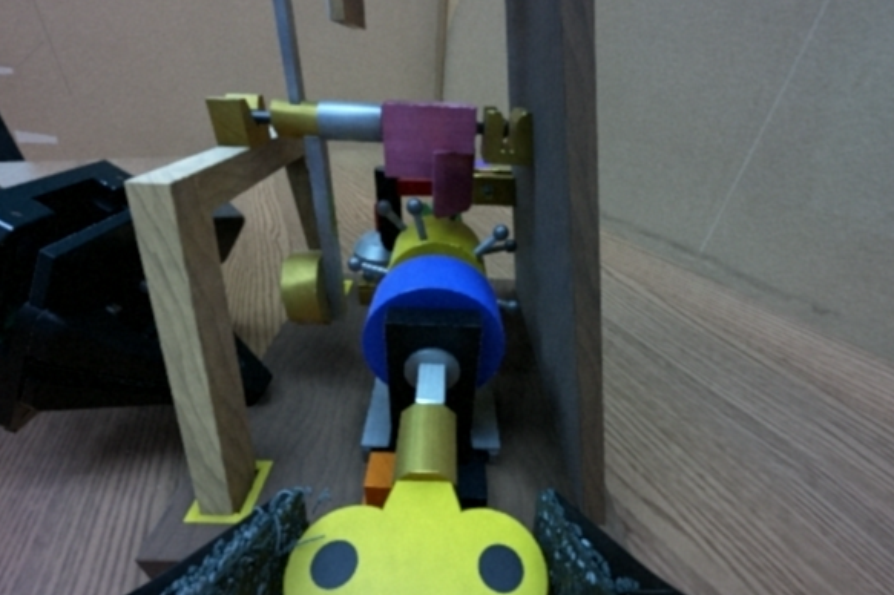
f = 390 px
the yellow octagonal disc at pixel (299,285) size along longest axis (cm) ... 3.5
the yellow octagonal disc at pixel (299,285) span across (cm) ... 2.0
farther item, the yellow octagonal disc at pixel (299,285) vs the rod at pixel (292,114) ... yellow octagonal disc
